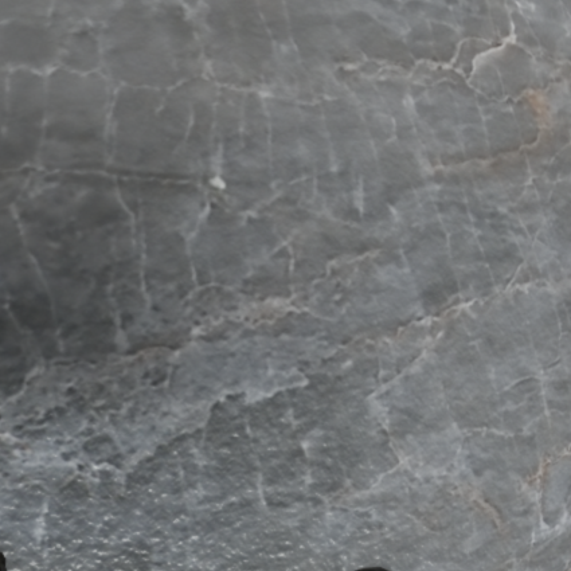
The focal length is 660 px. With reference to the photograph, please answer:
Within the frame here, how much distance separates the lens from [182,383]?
0.181 metres

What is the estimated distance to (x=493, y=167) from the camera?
0.771 ft

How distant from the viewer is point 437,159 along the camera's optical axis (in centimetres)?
22.5

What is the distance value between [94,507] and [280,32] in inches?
6.24

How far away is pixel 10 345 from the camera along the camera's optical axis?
0.164m

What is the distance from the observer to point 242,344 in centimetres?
18.9

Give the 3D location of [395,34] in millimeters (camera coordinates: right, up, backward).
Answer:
(42, 91, -228)

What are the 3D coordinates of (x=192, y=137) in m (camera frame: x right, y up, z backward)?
(-0.027, 0.044, -0.192)

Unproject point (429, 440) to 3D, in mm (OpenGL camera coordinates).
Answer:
(47, -50, -208)

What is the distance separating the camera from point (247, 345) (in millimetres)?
189

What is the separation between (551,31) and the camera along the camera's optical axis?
0.863 ft

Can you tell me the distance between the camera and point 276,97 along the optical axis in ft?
0.673

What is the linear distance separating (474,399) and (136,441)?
113mm

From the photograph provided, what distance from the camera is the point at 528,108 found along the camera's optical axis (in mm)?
248

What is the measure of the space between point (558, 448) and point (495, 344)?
5.0 cm
